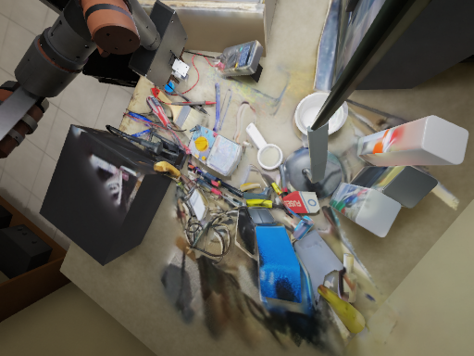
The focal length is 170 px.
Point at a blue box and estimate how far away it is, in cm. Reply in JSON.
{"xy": [271, 240], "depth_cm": 48.6}
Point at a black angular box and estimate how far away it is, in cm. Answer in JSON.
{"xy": [88, 172], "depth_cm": 47.1}
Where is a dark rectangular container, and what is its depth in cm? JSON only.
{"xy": [414, 188], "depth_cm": 30.5}
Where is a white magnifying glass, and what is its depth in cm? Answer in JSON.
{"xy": [270, 158], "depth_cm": 48.3}
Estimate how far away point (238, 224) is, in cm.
51.4
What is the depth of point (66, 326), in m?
1.274
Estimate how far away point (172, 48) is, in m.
0.393
